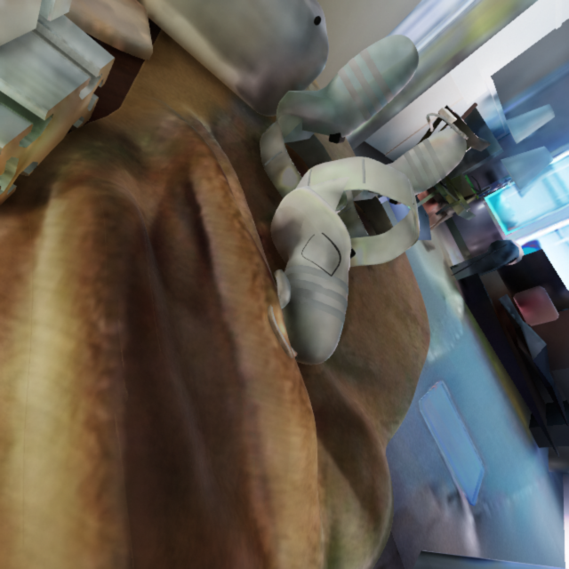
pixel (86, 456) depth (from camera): 9 cm
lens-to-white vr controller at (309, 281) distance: 17 cm
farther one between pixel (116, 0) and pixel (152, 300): Pixel (116, 0)
